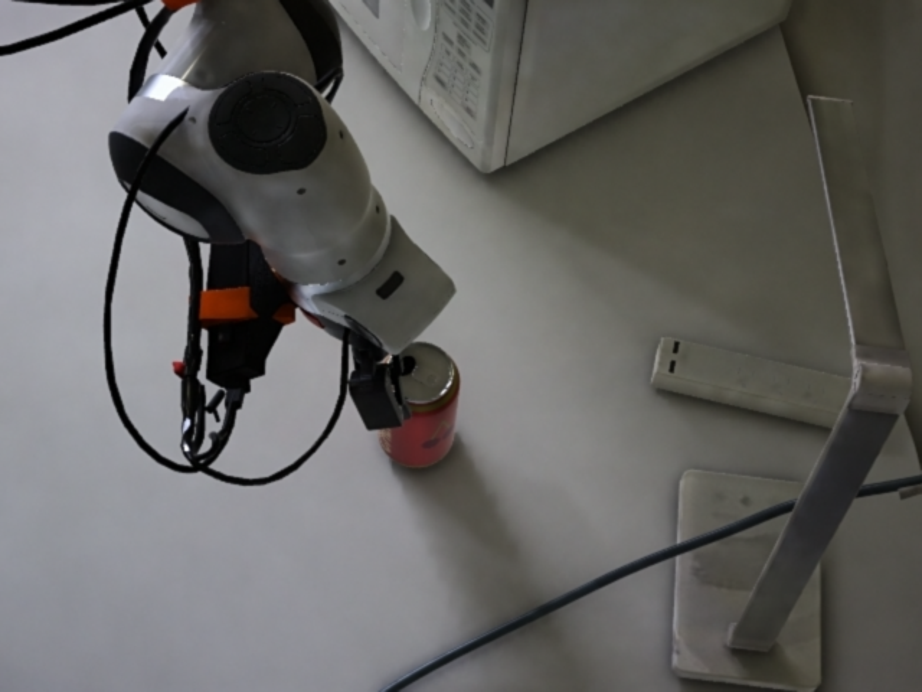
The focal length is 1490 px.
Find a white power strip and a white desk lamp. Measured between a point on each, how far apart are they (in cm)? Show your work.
White power strip: pixel (709, 371), depth ≈ 130.7 cm
White desk lamp: pixel (762, 577), depth ≈ 110.2 cm
Difference across the image ≈ 14.9 cm
Depth difference = 130.7 − 110.2 = 20.5 cm
Straight-line distance = √(difference across the image² + depth difference²) = √(14.9² + 20.5²) = 25.3 cm
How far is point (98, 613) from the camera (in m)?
1.20
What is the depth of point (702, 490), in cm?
126.4
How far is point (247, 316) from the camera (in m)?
1.02
